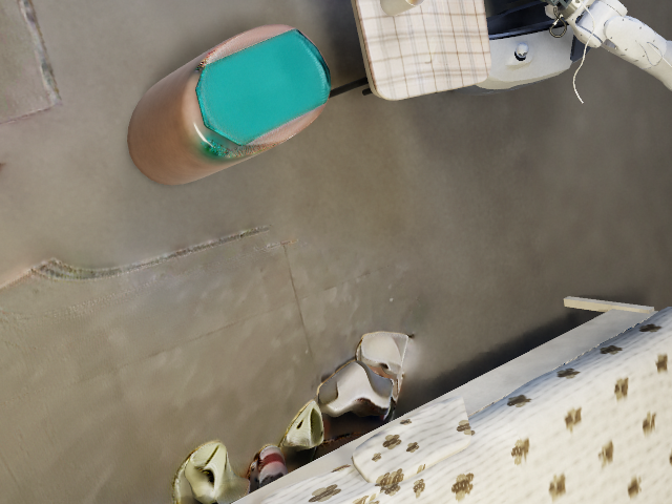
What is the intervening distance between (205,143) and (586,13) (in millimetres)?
931

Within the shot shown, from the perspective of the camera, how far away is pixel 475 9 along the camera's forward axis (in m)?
1.661

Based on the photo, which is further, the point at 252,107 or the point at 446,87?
the point at 446,87

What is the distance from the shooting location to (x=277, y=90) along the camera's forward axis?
1.424 meters

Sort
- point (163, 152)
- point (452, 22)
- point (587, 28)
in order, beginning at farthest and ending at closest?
1. point (452, 22)
2. point (163, 152)
3. point (587, 28)

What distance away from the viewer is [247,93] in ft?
4.549

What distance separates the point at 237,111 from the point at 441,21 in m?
0.631

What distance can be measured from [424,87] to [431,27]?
0.526 ft

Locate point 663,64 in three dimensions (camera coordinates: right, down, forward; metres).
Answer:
(0.804, -0.461, 1.472)

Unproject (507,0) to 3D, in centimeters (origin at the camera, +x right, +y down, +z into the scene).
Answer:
(57.2, -83.9, 199.5)

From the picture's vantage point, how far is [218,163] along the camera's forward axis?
4.664ft

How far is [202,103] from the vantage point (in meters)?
1.335

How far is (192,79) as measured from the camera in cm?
134.0

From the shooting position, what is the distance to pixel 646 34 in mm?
1394

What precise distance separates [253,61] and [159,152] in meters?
0.346

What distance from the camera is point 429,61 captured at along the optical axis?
5.219ft

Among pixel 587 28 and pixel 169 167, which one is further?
pixel 169 167
